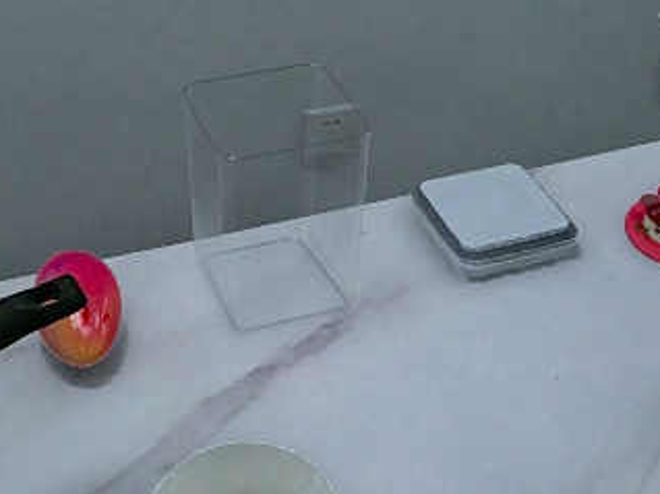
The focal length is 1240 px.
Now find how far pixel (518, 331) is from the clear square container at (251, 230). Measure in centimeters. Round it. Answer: 24
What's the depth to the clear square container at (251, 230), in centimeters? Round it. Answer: 91
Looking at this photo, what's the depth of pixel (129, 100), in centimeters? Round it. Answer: 181
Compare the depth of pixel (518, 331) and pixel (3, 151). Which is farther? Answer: pixel (3, 151)
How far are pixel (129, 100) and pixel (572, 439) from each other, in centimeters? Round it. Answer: 108
